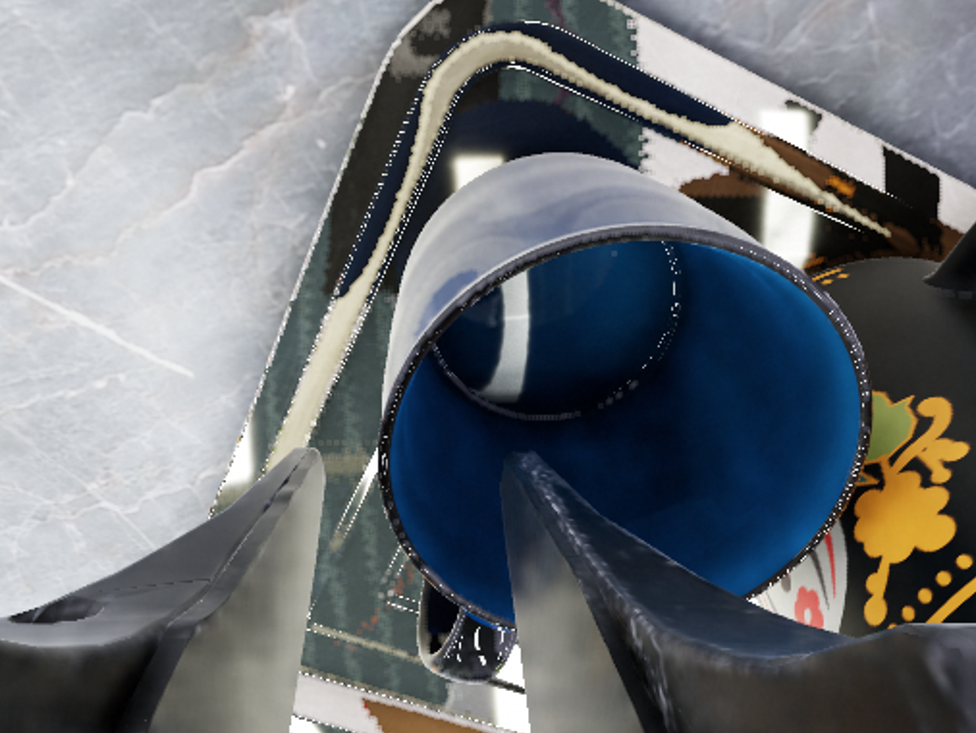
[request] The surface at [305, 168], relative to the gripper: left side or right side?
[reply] left
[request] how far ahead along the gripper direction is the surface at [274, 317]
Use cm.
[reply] 6.9
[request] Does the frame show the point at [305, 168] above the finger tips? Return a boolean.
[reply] True
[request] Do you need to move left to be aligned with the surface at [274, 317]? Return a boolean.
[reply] True
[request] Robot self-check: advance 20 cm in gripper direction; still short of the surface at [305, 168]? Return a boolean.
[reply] False
